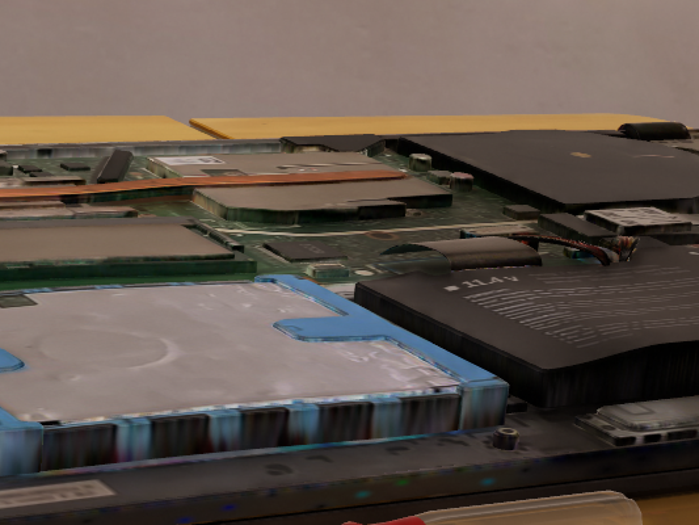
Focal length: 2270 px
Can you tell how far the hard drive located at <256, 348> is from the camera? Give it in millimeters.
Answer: 401mm.
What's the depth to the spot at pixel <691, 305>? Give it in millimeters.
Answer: 453mm.
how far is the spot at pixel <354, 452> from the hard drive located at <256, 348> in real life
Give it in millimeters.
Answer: 34mm.
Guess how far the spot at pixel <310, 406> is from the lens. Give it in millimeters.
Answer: 375mm.
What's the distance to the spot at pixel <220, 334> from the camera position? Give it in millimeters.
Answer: 408mm.
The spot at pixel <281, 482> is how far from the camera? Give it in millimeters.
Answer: 359mm.
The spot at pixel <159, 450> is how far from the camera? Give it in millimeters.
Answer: 361mm.
